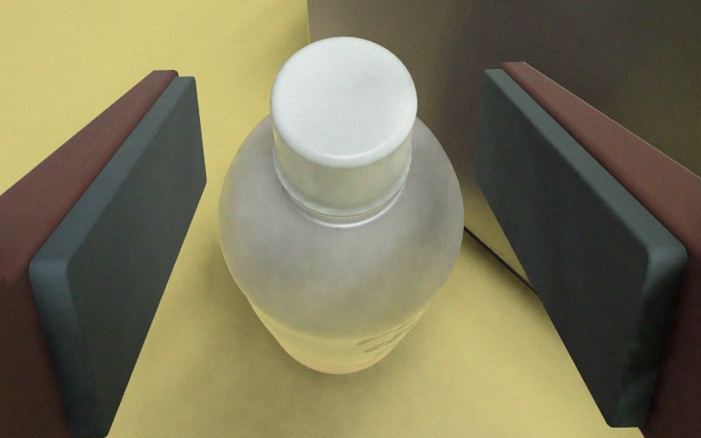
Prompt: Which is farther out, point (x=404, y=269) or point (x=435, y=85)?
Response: Point (x=435, y=85)

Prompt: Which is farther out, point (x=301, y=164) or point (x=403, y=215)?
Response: Point (x=403, y=215)

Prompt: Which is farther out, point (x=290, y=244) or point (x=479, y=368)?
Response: Point (x=479, y=368)

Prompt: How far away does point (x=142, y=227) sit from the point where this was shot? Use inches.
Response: Around 2.8 inches

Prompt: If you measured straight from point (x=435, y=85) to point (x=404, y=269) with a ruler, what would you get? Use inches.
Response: Around 3.0 inches

